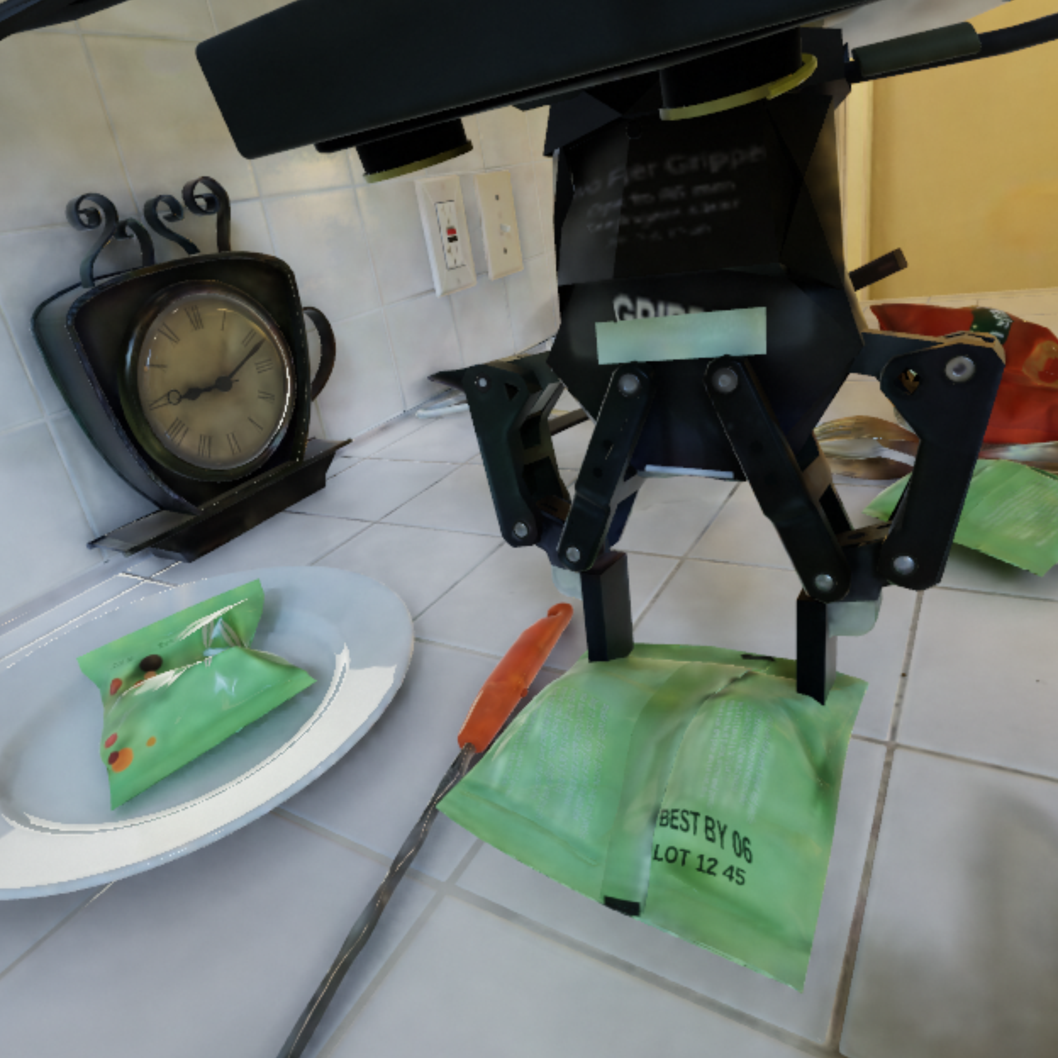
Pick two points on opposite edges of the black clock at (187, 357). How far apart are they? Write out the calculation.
Physical span ≈ 23.3 cm
Edges: (146, 200), (236, 537)
Apparent span = √((236 − 146)² + (537 − 200)²) = 349 px
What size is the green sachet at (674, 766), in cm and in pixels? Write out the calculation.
Physical span ≈ 8.2 cm
Edges: (529, 702), (833, 837)
Apparent span = √((833 − 529)² + (837 − 702)²) = 333 px
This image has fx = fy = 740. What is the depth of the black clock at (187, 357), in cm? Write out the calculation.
Distance from the camera = focal length × physical span ÷ apparent span = 740 × 23.3 ÷ 349 = 49.4 cm
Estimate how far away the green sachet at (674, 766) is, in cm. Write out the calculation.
Distance from the camera = focal length × physical span ÷ apparent span = 740 × 8.2 ÷ 333 = 18.2 cm
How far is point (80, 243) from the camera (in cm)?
48.7
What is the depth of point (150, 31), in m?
0.516
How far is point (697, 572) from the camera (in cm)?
38.4
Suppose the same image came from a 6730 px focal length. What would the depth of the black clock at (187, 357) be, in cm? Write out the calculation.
Distance from the camera = focal length × physical span ÷ apparent span = 6730 × 23.3 ÷ 349 = 449.3 cm
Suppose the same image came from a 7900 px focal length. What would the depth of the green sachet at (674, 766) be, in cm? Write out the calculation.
Distance from the camera = focal length × physical span ÷ apparent span = 7900 × 8.2 ÷ 333 = 194.5 cm
